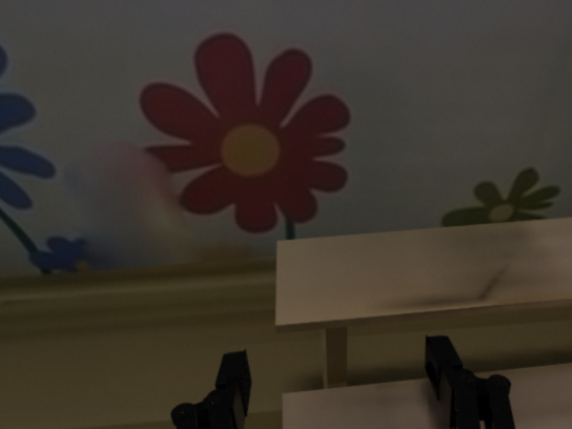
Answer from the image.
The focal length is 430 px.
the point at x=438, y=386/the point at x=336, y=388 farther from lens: the point at x=336, y=388
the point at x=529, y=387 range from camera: 18 cm
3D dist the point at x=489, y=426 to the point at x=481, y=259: 7 cm
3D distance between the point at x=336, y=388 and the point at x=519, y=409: 8 cm
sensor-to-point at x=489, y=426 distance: 14 cm
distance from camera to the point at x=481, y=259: 19 cm
